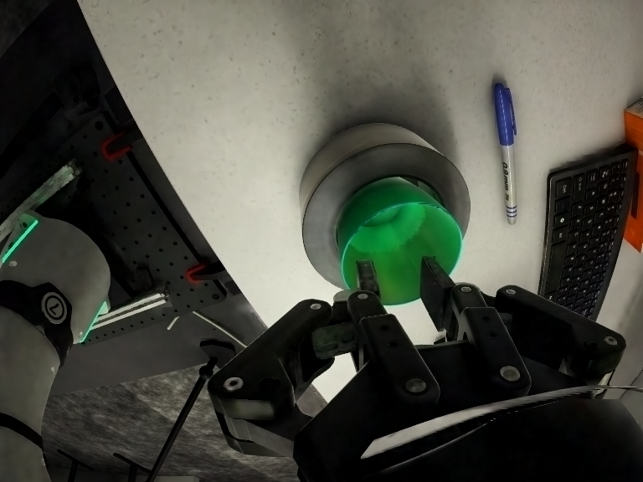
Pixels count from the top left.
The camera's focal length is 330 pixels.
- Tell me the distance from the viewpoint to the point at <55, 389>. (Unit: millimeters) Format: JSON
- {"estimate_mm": 618}
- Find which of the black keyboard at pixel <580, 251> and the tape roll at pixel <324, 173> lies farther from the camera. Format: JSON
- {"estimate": "black keyboard"}
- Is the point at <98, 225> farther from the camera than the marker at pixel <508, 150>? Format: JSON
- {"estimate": true}
